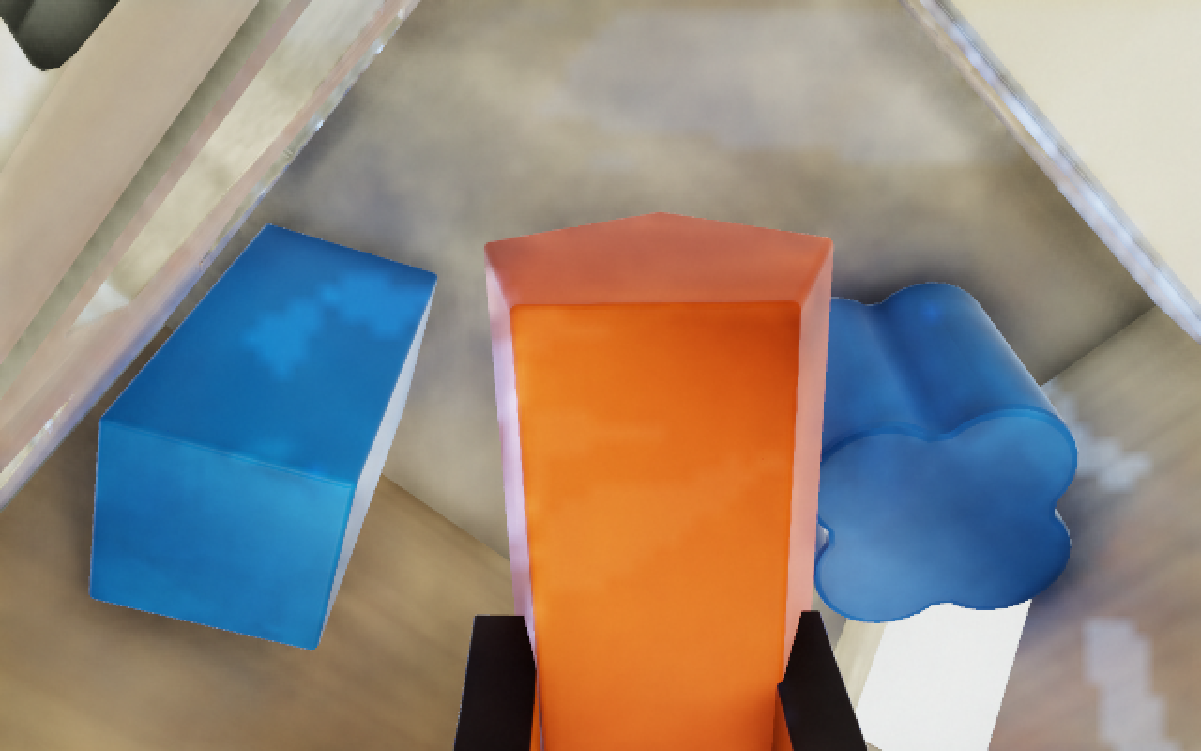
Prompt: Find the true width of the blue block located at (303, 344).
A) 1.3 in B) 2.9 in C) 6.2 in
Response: A)

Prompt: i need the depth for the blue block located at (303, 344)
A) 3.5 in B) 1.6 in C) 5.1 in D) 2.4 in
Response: C)

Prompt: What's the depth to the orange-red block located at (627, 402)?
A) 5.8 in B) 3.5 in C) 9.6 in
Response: B)

